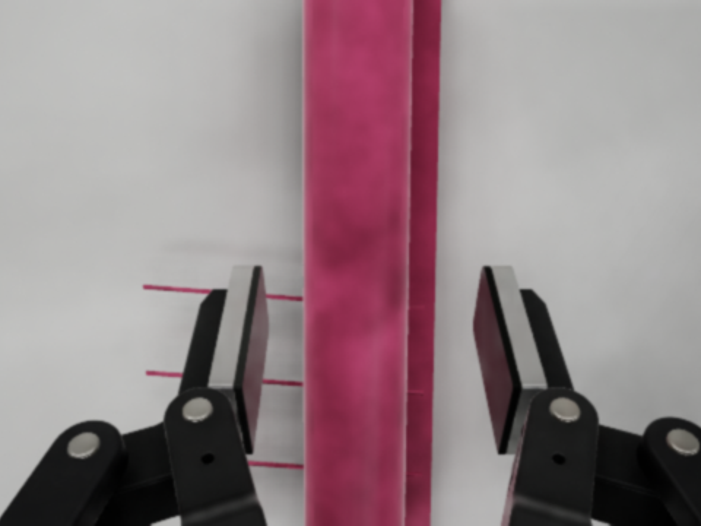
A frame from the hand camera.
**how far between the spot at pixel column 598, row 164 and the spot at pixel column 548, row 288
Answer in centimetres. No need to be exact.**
approx 4 cm

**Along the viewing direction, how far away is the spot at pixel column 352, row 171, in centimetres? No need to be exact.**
Its depth is about 17 cm.

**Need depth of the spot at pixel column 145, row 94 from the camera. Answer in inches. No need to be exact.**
Depth: 8 in.

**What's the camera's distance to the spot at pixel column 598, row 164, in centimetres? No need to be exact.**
The depth is 20 cm.

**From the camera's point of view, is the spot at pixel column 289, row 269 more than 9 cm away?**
Yes.

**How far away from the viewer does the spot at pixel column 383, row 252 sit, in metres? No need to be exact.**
I'd estimate 0.17 m.

